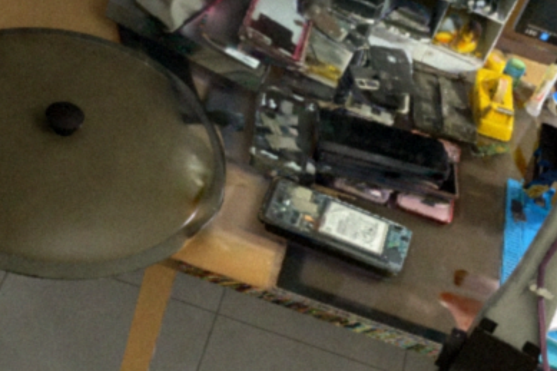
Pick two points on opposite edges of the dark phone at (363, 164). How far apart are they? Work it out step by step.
True size ≈ 15.7 cm
Edge pixels: (318, 152), (440, 187)
Size in pixels = √((440 − 318)² + (187 − 152)²) = 127 px
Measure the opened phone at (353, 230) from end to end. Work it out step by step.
True size ≈ 17.2 cm
Edge pixels: (265, 197), (406, 250)
Size in pixels = √((406 − 265)² + (250 − 197)²) = 151 px
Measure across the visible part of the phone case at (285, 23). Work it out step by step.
True size ≈ 8.9 cm
Edge pixels: (249, 8), (310, 34)
Size in pixels = √((310 − 249)² + (34 − 8)²) = 66 px
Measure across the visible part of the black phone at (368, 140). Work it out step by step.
True size ≈ 17.4 cm
Edge pixels: (313, 125), (449, 163)
Size in pixels = √((449 − 313)² + (163 − 125)²) = 141 px
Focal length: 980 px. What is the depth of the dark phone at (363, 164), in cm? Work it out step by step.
Distance from the camera = focal length × true size ÷ size in pixels = 980 × 15.7 ÷ 127 = 121.1 cm
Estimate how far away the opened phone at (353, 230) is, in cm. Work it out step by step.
Distance from the camera = focal length × true size ÷ size in pixels = 980 × 17.2 ÷ 151 = 111.6 cm
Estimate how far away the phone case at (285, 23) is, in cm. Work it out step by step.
Distance from the camera = focal length × true size ÷ size in pixels = 980 × 8.9 ÷ 66 = 132.2 cm
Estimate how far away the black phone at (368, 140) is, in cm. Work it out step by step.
Distance from the camera = focal length × true size ÷ size in pixels = 980 × 17.4 ÷ 141 = 120.9 cm
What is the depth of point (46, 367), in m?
1.767
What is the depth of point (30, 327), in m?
1.809
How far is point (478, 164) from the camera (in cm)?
130.3
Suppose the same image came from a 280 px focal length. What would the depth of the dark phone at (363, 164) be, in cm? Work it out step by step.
Distance from the camera = focal length × true size ÷ size in pixels = 280 × 15.7 ÷ 127 = 34.6 cm
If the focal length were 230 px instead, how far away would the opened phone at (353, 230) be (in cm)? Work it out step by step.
Distance from the camera = focal length × true size ÷ size in pixels = 230 × 17.2 ÷ 151 = 26.2 cm
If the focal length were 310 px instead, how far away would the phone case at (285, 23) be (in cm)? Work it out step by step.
Distance from the camera = focal length × true size ÷ size in pixels = 310 × 8.9 ÷ 66 = 41.8 cm
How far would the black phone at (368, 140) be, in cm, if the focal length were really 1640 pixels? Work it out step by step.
Distance from the camera = focal length × true size ÷ size in pixels = 1640 × 17.4 ÷ 141 = 202.4 cm
